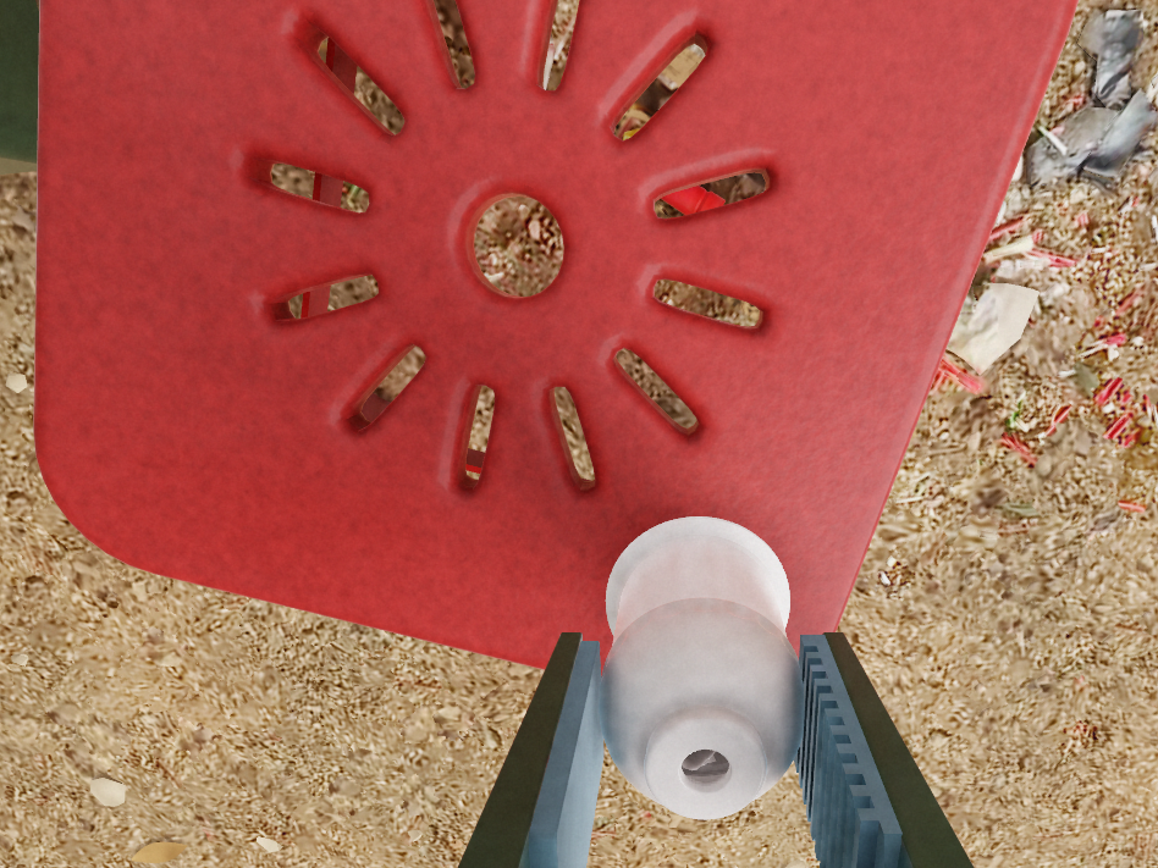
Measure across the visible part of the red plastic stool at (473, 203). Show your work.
Actual span ≈ 20.5 cm
Edges: (36, 197), (999, 211)
Span in the image = √((999 − 36)² + (211 − 197)²) = 963 px
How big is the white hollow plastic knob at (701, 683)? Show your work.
Actual span ≈ 3.4 cm
Edges: (701, 597), (701, 819)
Span in the image = 819 − 597 = 222 px
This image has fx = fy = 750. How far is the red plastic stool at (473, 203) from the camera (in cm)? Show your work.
Distance from the camera = focal length × actual span / span in the image = 750 × 20.5 / 963 = 16.0 cm
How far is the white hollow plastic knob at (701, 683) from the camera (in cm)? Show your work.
Distance from the camera = focal length × actual span / span in the image = 750 × 3.4 / 222 = 11.5 cm
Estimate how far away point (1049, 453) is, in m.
0.442
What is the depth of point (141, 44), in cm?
15.1
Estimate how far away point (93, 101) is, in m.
0.154
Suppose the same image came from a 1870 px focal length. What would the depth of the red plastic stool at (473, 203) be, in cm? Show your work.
Distance from the camera = focal length × actual span / span in the image = 1870 × 20.5 / 963 = 39.8 cm
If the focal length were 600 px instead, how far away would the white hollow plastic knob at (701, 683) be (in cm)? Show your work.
Distance from the camera = focal length × actual span / span in the image = 600 × 3.4 / 222 = 9.2 cm
